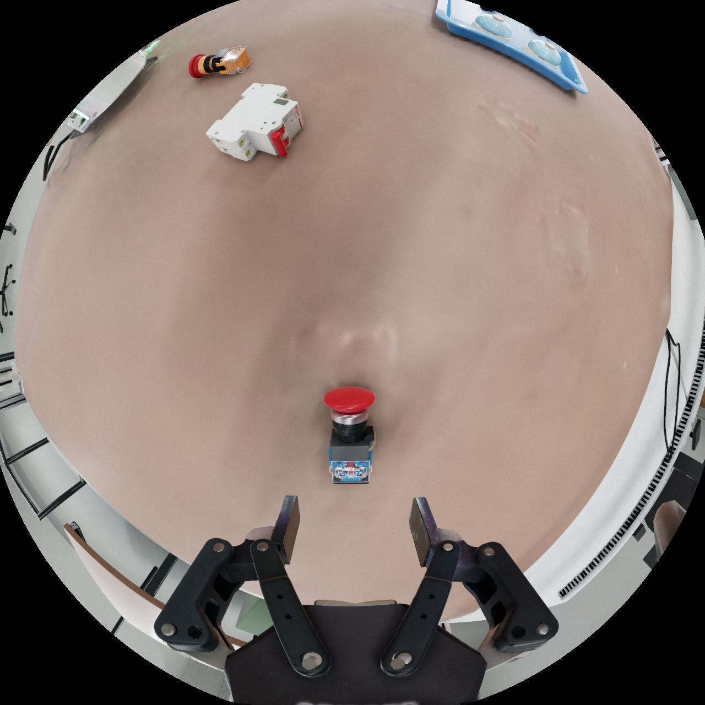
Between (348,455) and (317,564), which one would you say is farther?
(317,564)

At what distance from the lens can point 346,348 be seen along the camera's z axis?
0.207 meters

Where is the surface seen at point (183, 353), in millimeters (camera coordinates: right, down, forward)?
(-162, 1, 209)

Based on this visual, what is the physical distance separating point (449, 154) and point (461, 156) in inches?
0.48

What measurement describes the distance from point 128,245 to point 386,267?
0.283 meters

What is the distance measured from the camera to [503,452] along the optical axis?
0.737 feet

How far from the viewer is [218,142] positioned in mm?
154

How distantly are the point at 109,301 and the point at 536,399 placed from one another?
49.1 centimetres

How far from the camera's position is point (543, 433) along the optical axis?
0.222 meters

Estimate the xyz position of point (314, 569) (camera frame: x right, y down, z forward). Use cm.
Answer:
(-5.2, 29.6, 25.6)

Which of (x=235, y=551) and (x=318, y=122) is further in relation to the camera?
(x=318, y=122)

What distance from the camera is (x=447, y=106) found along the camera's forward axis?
0.543 ft

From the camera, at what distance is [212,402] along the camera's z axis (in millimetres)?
216

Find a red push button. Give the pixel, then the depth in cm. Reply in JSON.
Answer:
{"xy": [342, 402], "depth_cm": 17.7}

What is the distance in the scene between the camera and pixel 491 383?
212 millimetres

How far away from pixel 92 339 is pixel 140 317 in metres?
0.112

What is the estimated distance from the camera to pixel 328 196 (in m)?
0.187

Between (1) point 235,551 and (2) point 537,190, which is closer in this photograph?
(1) point 235,551
